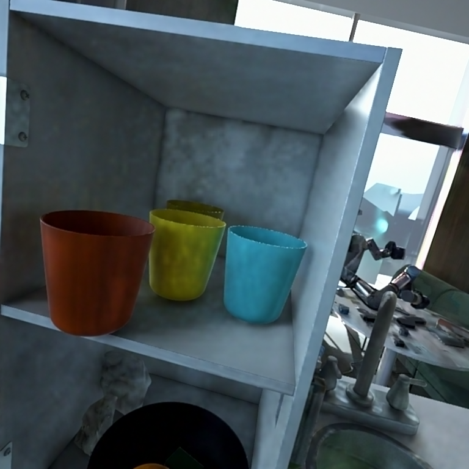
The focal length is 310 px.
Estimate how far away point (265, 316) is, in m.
0.285
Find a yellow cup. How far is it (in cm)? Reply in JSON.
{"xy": [187, 242], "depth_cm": 28.3}
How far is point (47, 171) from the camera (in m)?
0.263
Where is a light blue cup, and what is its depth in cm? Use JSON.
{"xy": [260, 264], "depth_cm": 26.7}
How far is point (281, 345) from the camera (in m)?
0.265
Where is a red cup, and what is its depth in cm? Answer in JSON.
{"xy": [77, 275], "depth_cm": 20.0}
